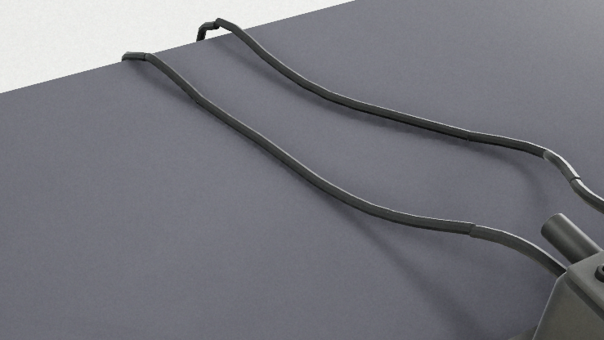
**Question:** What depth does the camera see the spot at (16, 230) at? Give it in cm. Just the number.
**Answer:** 29.4

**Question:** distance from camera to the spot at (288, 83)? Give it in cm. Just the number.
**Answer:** 37.4

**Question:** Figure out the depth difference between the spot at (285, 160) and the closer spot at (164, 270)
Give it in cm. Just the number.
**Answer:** 4.3

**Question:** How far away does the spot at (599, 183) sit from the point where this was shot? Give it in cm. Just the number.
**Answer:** 33.0

